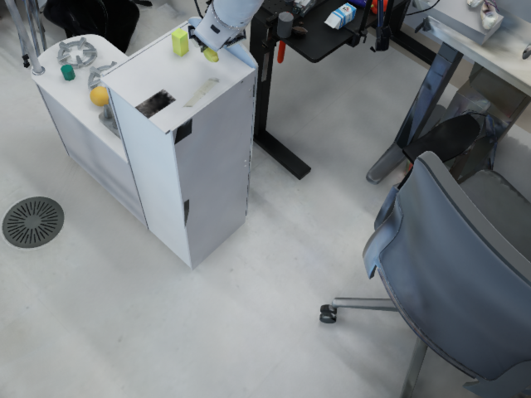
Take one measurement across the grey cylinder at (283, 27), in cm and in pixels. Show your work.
Physical span ≈ 7.3 cm
Edge pixels: (282, 37), (286, 12)
Span in the image = sqrt((286 - 282)^2 + (37 - 12)^2) = 25 px
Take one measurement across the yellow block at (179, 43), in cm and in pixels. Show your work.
Physical span ≈ 7.0 cm
Edge pixels: (178, 27), (181, 56)
Span in the image = sqrt((181 - 178)^2 + (56 - 27)^2) = 29 px
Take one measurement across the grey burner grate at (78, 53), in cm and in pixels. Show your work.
Physical span ≈ 13.6 cm
Edge pixels: (57, 58), (97, 50)
Span in the image = sqrt((97 - 57)^2 + (58 - 50)^2) = 41 px
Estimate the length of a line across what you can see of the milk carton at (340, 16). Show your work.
Physical span ≈ 10.5 cm
Edge pixels: (328, 25), (355, 7)
Span in the image = sqrt((355 - 328)^2 + (25 - 7)^2) = 32 px
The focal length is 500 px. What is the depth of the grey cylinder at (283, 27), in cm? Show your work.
Depth = focal length * physical span / span in the image = 500 * 7.3 / 25 = 146.0 cm
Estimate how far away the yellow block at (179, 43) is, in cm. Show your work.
Depth = focal length * physical span / span in the image = 500 * 7.0 / 29 = 120.7 cm
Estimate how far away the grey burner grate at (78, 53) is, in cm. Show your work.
Depth = focal length * physical span / span in the image = 500 * 13.6 / 41 = 165.9 cm
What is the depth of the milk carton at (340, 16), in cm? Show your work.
Depth = focal length * physical span / span in the image = 500 * 10.5 / 32 = 164.1 cm
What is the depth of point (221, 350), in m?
1.74
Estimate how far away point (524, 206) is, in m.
1.50
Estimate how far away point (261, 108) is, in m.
2.04
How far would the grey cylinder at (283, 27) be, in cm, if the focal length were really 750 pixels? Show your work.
Depth = focal length * physical span / span in the image = 750 * 7.3 / 25 = 219.0 cm
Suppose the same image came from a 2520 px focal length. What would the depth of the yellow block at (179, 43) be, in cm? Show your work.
Depth = focal length * physical span / span in the image = 2520 * 7.0 / 29 = 608.3 cm
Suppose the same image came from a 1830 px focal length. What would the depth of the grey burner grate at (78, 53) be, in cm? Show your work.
Depth = focal length * physical span / span in the image = 1830 * 13.6 / 41 = 607.0 cm
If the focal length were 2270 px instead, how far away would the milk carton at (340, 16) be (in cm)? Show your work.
Depth = focal length * physical span / span in the image = 2270 * 10.5 / 32 = 744.8 cm
